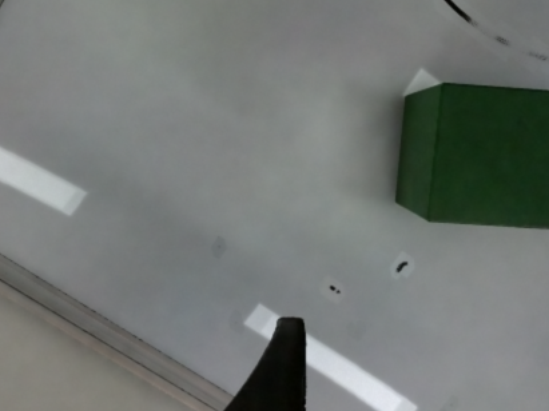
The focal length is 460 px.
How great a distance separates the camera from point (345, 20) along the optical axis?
203mm

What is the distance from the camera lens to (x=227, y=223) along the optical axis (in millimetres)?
220

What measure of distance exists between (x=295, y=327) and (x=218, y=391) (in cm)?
14.7

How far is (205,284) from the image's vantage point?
22.5 cm

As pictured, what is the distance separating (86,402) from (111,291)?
73 mm

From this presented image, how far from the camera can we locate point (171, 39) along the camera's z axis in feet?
0.682

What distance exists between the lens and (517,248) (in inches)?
8.55

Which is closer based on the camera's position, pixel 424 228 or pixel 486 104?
pixel 486 104

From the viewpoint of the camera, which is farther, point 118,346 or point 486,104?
point 118,346

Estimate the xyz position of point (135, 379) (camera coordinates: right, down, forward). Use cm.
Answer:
(-7.5, 9.5, 25.2)

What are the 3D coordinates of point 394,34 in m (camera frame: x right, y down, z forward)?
(0.054, -0.077, 0.203)

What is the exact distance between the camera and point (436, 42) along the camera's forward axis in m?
0.203

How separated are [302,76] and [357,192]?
59 mm

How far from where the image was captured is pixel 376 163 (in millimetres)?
212

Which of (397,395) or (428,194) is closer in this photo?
(428,194)

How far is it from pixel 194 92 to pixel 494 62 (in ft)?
0.452

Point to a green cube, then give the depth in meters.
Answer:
(513, 135), 0.160 meters

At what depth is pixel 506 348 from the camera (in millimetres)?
226
